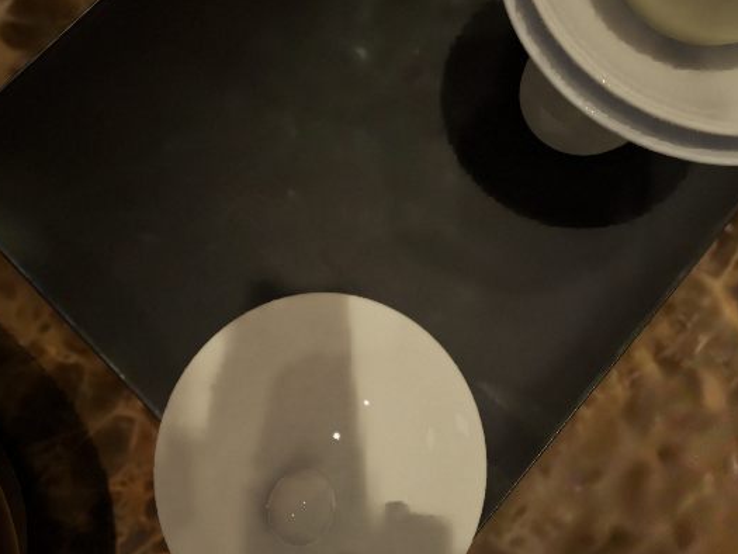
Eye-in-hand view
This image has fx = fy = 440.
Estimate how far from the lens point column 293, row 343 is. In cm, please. roughly 13.0 centimetres
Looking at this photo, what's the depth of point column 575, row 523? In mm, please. roughly 256 millimetres
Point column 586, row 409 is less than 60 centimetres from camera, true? yes
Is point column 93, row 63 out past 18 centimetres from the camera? yes
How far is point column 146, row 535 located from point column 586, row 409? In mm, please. roughly 259 millimetres
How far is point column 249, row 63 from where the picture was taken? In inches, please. roughly 10.8 inches
